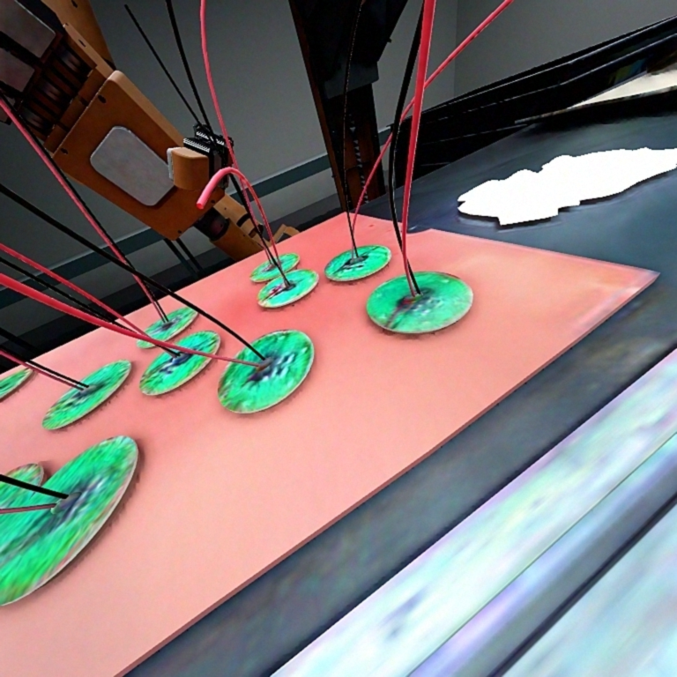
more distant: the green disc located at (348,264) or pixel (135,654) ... The green disc located at (348,264)
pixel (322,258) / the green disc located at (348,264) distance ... 5.3 centimeters
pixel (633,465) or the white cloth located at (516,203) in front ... Pixel (633,465)
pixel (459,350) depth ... 10.2 centimeters
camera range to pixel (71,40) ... 19.0 centimeters
